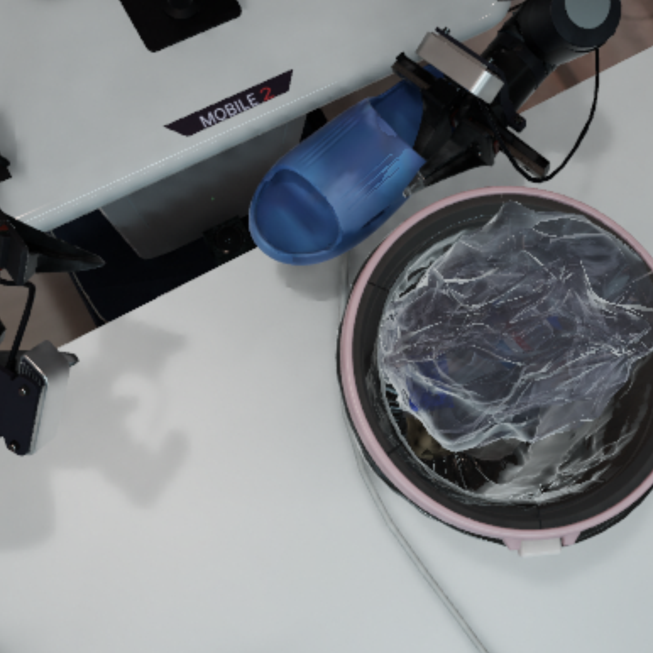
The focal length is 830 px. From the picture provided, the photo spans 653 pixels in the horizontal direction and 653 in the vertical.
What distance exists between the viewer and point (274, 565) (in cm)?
77.5

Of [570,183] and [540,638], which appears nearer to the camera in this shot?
[540,638]

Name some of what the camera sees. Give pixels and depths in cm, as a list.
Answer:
- clear plastic trash (542, 295): 53.6 cm
- trash can (525, 538): 53.9 cm
- gray cable (450, 608): 76.9 cm

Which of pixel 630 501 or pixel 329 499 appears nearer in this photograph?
pixel 630 501

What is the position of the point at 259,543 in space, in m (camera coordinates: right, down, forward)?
(-0.063, 0.205, 0.779)

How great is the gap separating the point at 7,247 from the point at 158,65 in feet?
1.380

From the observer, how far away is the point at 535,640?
0.774 metres

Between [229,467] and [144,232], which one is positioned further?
[144,232]

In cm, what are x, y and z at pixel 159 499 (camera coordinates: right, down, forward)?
(-15.5, 16.3, 78.3)

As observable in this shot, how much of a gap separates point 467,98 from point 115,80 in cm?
38.3

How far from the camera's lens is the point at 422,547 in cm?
78.8

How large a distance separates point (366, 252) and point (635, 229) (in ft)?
0.971

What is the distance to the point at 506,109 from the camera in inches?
27.97

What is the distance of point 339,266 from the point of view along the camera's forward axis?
2.798ft

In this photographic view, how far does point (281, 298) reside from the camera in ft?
2.756

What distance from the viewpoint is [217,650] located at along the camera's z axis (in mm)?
752

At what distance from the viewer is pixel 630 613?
0.786m

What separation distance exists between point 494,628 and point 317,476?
0.734 feet
